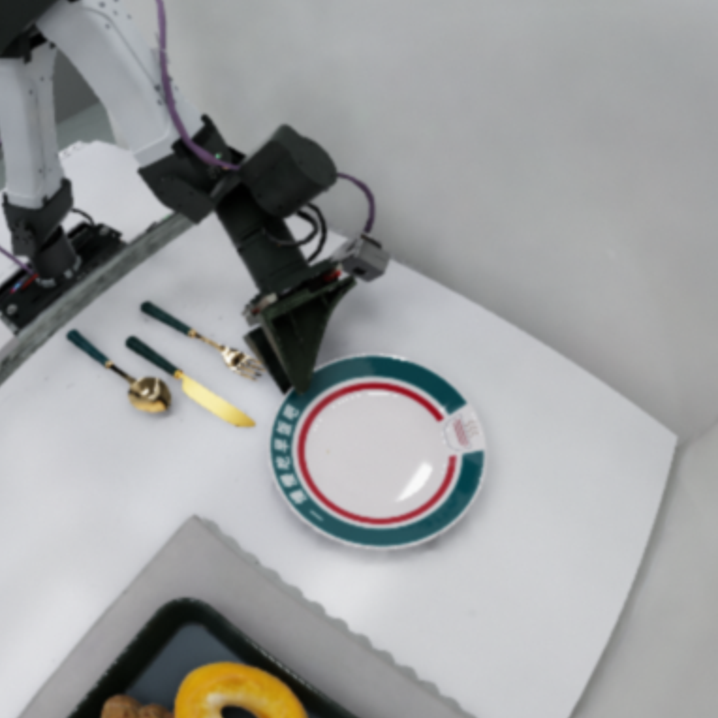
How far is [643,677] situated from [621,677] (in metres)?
0.036

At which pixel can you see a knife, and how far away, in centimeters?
(196, 393), 44.9 centimeters

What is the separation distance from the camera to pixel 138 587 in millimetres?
323

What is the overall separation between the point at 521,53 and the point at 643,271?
0.793 feet

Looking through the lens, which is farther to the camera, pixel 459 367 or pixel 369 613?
pixel 459 367

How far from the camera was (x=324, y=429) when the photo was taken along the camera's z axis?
0.432 m

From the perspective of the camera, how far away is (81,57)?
0.281 meters

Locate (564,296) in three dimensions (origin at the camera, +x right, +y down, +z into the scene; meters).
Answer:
(0.235, -0.079, 0.492)

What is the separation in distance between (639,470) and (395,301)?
0.347 m

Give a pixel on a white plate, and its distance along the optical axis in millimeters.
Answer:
(403, 470), 411 millimeters

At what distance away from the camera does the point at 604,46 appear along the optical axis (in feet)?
0.957

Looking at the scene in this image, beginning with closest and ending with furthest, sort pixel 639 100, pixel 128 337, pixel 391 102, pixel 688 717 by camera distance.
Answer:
pixel 688 717 → pixel 639 100 → pixel 391 102 → pixel 128 337

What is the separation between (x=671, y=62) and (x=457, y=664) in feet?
1.739

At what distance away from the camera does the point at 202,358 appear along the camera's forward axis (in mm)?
484

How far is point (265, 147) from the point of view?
36.1cm

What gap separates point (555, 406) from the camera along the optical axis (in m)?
0.477

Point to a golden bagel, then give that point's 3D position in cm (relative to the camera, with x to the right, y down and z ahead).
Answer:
[202, 707], at (-10.7, 23.7, 23.7)

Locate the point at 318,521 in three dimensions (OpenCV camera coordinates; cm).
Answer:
(-3.3, 13.4, 36.0)

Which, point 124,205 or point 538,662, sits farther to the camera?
point 124,205

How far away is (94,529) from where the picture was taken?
35.7 cm
